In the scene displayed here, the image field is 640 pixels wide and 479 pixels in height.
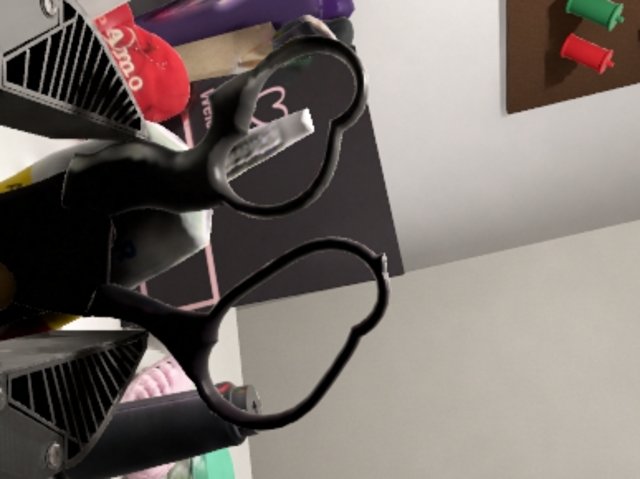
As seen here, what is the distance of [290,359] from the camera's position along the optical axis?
151.1 cm

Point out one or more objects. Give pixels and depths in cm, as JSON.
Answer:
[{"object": "small green-lidded jar", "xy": [176, 478], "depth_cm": 60.7}]

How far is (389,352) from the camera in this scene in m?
1.464

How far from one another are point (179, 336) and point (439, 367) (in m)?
1.293

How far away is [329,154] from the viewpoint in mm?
180

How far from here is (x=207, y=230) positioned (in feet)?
0.668

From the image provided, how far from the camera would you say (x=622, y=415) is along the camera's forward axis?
1300 millimetres

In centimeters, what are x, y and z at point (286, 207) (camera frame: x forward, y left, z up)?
(18.1, 0.8, 0.8)

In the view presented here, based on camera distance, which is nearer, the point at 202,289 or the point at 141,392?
the point at 141,392

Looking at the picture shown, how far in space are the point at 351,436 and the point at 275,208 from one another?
4.248 feet

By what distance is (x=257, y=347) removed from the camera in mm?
1540

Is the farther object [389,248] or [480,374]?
[480,374]

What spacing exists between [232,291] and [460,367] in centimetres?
129.1

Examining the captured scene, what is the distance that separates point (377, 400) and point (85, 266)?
4.230ft

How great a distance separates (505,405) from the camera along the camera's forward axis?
1362 millimetres

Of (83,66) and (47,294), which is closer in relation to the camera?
(83,66)

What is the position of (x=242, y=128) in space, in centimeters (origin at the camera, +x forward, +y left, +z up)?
(18.5, 1.9, 2.8)

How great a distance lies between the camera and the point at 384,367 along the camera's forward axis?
4.768 feet
